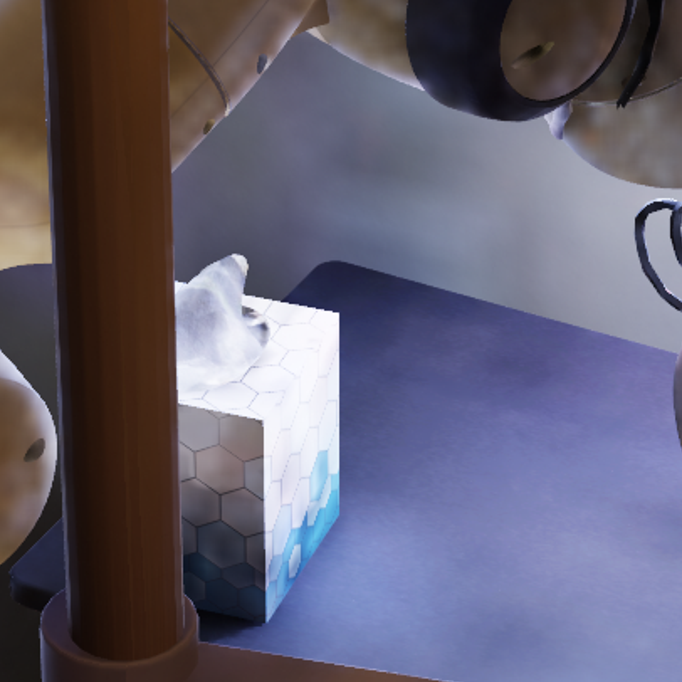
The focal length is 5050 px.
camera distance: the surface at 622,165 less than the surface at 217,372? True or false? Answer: True
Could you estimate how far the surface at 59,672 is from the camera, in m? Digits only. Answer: 1.64
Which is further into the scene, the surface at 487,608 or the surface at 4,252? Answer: surface at 487,608
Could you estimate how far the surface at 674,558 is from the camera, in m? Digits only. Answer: 2.66
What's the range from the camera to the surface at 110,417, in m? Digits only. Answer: 1.58
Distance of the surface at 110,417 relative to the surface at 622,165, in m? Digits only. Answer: 0.69
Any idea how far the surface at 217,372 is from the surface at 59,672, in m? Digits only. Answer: 0.96
